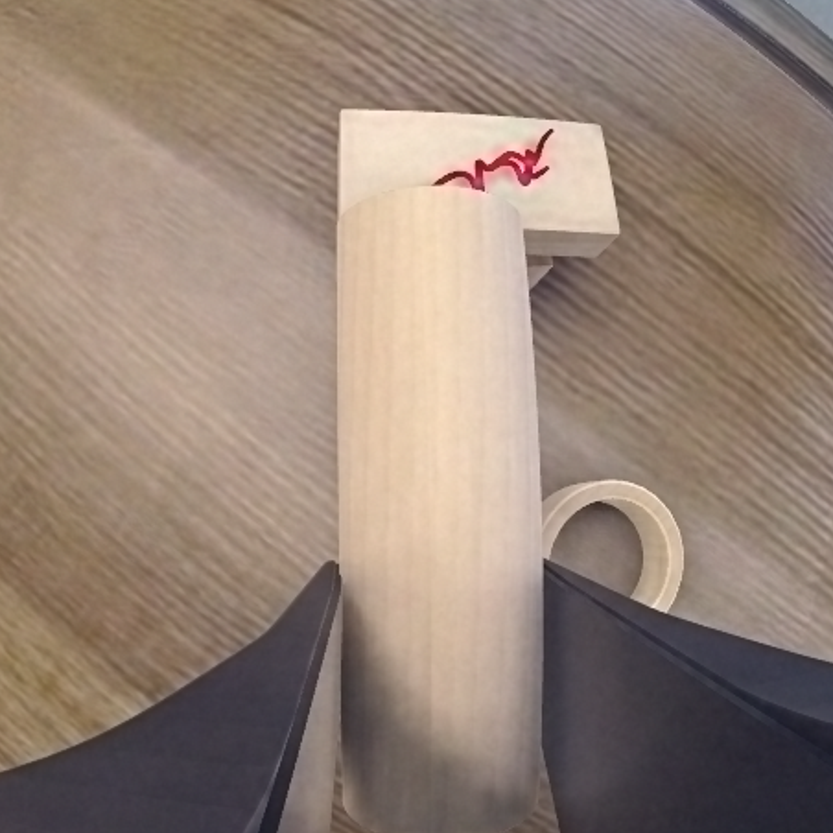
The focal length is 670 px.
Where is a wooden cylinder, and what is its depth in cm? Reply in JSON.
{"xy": [413, 675], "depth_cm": 7.9}
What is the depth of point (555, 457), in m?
0.172
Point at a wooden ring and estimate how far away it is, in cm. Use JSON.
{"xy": [669, 566], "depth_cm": 15.2}
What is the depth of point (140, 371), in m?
0.171
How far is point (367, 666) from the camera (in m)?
0.083
